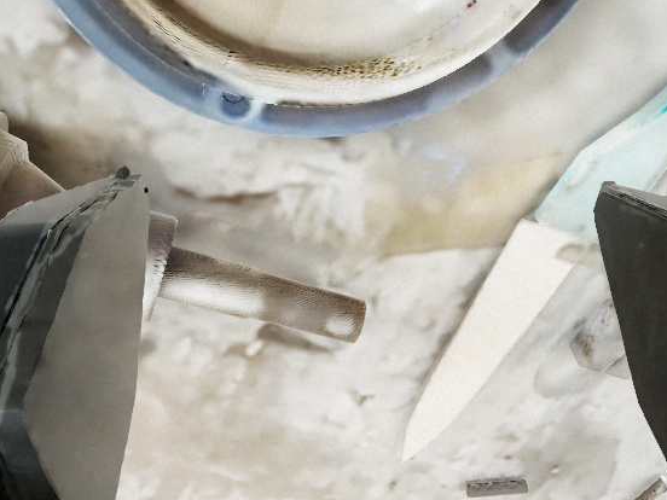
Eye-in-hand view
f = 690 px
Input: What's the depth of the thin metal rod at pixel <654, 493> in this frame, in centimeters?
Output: Somewhere near 23.2 cm.
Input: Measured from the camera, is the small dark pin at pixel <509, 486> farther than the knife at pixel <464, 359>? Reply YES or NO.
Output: YES
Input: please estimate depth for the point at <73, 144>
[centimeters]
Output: Maybe 15.9 cm.
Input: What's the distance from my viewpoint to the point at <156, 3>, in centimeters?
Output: Roughly 13.5 cm from the viewpoint.
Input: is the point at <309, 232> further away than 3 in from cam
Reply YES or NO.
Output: YES
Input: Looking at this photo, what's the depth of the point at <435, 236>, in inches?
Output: The point at <435, 236> sits about 7.0 in away.
